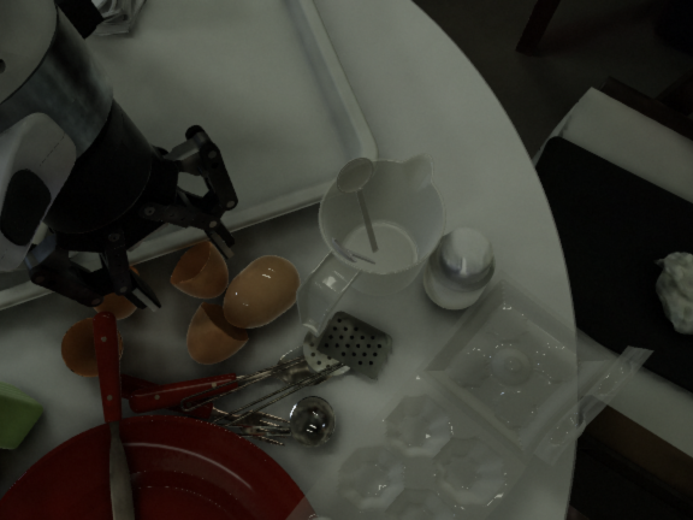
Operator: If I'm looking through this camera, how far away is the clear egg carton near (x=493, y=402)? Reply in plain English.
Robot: Somewhere near 46.7 centimeters.
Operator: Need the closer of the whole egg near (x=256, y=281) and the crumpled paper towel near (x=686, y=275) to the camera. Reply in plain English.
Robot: The whole egg, by the look of it.
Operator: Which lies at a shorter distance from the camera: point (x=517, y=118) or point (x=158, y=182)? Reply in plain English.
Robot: That's point (x=158, y=182).
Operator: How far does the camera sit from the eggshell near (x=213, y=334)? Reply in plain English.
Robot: I'd estimate 45.8 centimeters.
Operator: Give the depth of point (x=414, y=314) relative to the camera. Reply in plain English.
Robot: Roughly 50.4 centimeters.
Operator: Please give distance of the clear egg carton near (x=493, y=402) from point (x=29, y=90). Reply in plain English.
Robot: Estimated: 35.3 centimeters.
